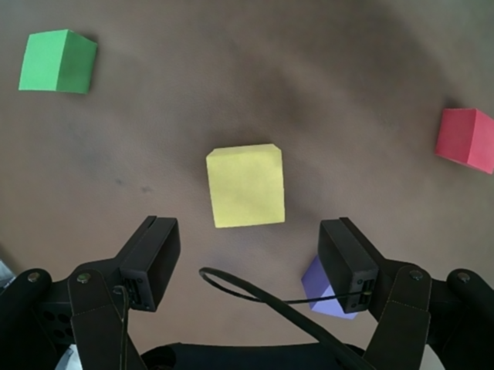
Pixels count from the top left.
Would moving the gripper 5.5 inches in its pointing direction leave it still before the red cube at (461, 132)? -> no
Would moving the gripper 6 inches in its pointing direction leave it still before the green cube at (58, 71)? -> no
Would moving the gripper 2 inches in its pointing direction leave it still before the yellow cube at (242, 184)? -> yes
Would moving the gripper 8 inches in its pointing direction leave it still before the surface at (370, 186)? -> no
Would moving the gripper 10 inches in its pointing direction leave it still before the surface at (481, 57)? -> no
Would moving the gripper 7.5 inches in its pointing direction leave it still before the surface at (468, 123)? -> no
To aim at the surface at (468, 123), where should the TCP go, across and up or down? -> 9.4 inches to the right, then 2.6 inches up
